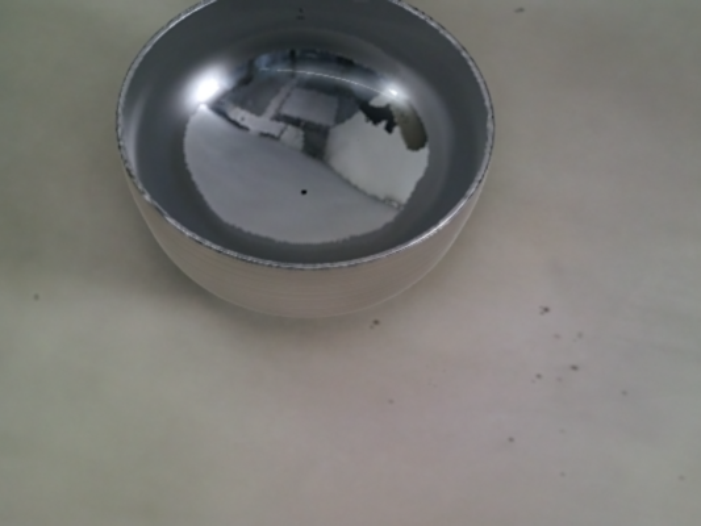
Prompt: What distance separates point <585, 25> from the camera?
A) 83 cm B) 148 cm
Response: A

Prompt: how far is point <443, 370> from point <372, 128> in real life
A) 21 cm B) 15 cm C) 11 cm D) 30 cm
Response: C

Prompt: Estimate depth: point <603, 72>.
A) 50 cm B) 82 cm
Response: B

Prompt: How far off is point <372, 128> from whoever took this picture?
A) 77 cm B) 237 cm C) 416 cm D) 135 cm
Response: A

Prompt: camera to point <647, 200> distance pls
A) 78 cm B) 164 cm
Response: A

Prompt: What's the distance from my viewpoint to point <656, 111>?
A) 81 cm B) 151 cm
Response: A

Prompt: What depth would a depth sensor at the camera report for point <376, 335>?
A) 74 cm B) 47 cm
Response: A

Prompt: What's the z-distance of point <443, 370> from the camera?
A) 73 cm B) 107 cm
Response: A

